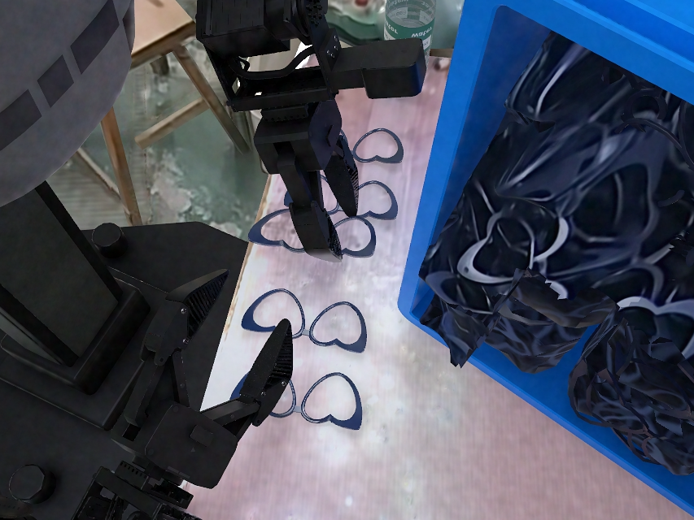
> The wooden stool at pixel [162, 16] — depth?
50.8 inches
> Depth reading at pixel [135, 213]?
60.2 inches
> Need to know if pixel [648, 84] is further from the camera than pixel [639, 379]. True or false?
False
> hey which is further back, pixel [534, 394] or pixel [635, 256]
Pixel [534, 394]
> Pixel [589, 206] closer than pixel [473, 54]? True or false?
False
